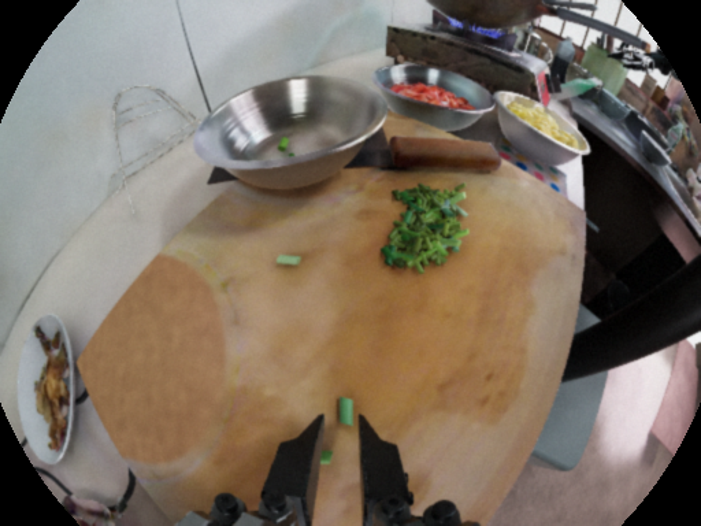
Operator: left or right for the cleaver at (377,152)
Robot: right
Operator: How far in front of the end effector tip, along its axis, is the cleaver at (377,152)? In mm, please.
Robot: 121 mm in the pointing direction.
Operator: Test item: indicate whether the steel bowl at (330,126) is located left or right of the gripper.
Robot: Left!
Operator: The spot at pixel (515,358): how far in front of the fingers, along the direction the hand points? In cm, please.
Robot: That'd be 2.6 cm.
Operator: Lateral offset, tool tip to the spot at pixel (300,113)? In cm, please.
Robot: That's 5.0 cm left.
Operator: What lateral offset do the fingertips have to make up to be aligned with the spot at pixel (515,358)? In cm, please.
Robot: Roughly 11.2 cm right for the spot at pixel (515,358).
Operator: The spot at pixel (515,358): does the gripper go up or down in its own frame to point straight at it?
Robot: In the gripper frame, pointing straight at the spot at pixel (515,358) requires the gripper to move up.
